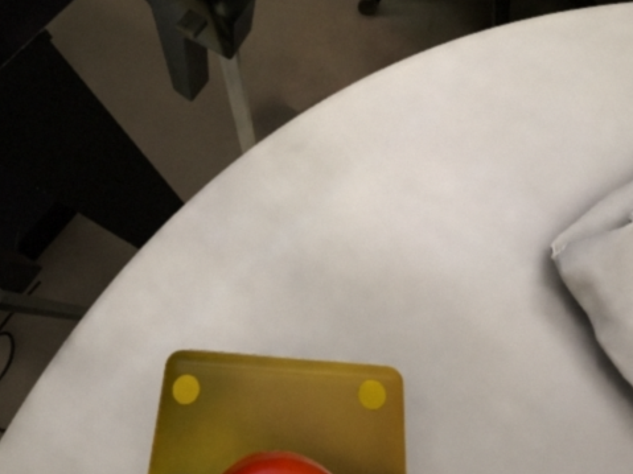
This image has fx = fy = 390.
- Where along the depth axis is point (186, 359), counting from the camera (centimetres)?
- The camera is 11.7 cm from point (186, 359).
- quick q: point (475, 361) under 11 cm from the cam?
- No.
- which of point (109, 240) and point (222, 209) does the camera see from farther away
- Point (109, 240) is more distant.
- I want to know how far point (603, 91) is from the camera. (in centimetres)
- 25.8 cm from the camera.
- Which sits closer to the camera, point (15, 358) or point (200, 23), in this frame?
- point (200, 23)
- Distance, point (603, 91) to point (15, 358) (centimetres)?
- approx 114.9 cm
